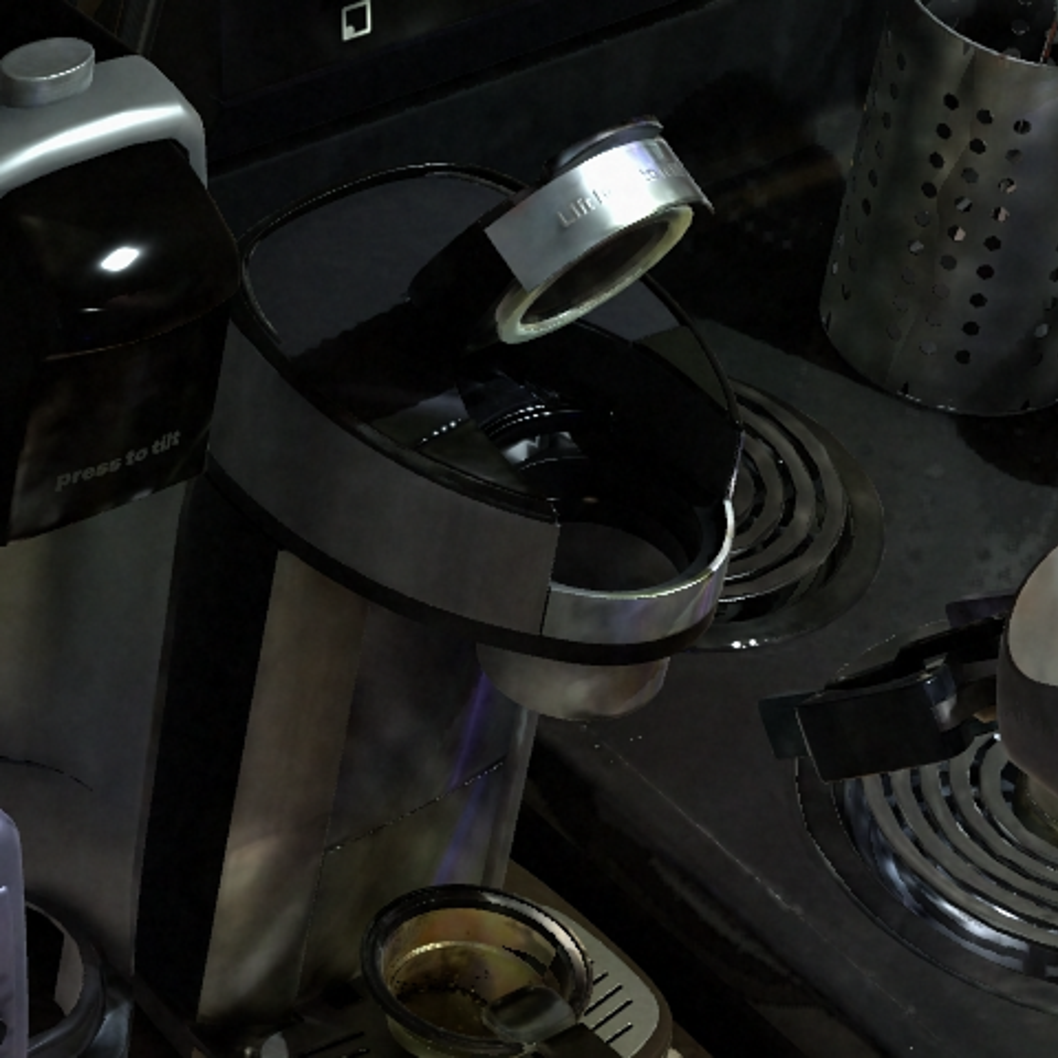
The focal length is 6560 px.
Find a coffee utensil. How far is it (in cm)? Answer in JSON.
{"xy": [428, 986], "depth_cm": 246.2}
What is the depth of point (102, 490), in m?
2.220
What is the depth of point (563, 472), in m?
2.319
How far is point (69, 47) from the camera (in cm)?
218.6
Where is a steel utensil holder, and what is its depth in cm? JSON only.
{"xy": [907, 177], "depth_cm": 270.3}
